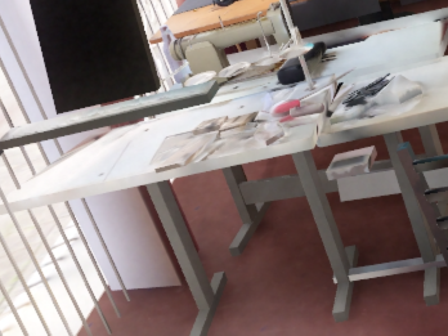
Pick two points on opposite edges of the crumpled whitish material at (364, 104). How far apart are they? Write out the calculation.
Real span: about 31.0 cm
Endpoints: (329, 121), (414, 82)
Span in pixels = sqrt((414 - 329)^2 + (121 - 82)^2) = 94 px
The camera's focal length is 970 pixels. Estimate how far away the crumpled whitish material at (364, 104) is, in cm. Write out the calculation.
Depth = focal length * real span / span in pixels = 970 * 31.0 / 94 = 319.9 cm
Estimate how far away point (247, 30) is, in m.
3.83
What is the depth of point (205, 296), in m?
3.71
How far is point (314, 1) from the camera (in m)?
4.00
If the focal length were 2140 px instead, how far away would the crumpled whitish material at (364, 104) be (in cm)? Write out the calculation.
Depth = focal length * real span / span in pixels = 2140 * 31.0 / 94 = 705.7 cm
